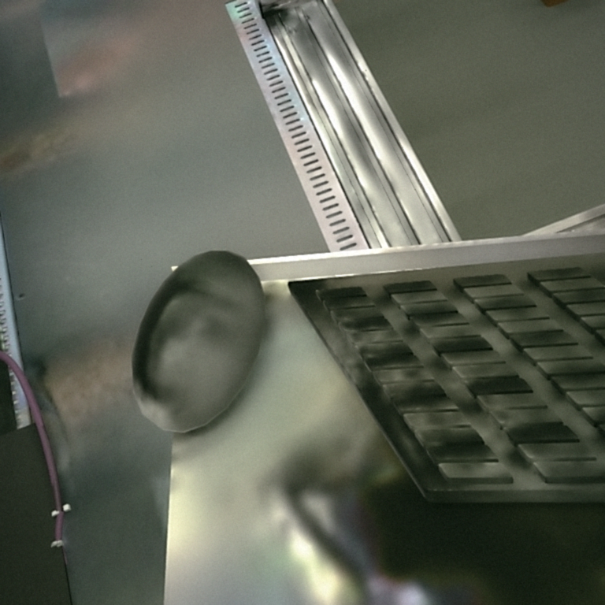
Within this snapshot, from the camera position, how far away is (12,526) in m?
0.667

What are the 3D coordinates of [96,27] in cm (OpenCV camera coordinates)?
(-27.8, -37.2, 97.2)

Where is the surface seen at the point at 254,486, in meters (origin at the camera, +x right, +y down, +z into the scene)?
(-0.019, 0.073, 0.287)

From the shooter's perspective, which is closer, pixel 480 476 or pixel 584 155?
pixel 480 476

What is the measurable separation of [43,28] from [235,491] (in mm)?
894

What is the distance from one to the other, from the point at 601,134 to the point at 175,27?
1.148 metres

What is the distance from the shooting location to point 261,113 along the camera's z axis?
2.812 ft

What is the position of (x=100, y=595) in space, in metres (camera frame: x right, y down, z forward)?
(-0.177, 0.256, 0.630)

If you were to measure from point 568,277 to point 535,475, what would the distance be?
0.097m

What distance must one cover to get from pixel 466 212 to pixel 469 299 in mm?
1385

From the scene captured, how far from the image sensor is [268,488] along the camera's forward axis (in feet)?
0.935

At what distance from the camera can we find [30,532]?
662 mm

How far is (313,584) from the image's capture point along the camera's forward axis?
25.1 cm

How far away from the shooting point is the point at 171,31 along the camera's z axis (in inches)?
37.23

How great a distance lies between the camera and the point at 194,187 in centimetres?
82.1

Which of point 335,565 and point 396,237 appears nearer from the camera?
point 335,565

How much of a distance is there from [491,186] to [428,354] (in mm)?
1454

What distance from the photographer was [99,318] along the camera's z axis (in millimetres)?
760

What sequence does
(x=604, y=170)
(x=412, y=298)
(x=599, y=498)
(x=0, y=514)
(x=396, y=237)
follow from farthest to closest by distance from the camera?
(x=604, y=170) > (x=396, y=237) > (x=0, y=514) > (x=412, y=298) > (x=599, y=498)

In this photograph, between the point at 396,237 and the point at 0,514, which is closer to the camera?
the point at 0,514

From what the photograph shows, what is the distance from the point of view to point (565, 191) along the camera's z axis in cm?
163.8

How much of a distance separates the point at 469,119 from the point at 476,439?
163.0 centimetres

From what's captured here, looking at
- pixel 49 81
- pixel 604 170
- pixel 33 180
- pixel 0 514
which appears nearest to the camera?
pixel 0 514
